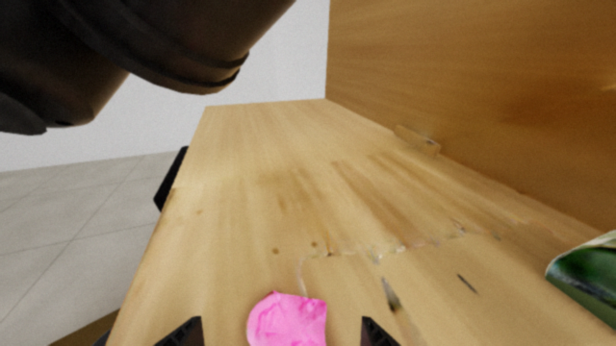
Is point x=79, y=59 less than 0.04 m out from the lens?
no

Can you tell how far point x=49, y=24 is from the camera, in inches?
~3.2 in

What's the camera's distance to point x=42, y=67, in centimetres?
~7.8 cm

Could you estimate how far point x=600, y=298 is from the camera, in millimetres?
~136 mm

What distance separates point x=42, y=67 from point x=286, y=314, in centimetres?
~18.5 cm

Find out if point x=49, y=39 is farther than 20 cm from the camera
no

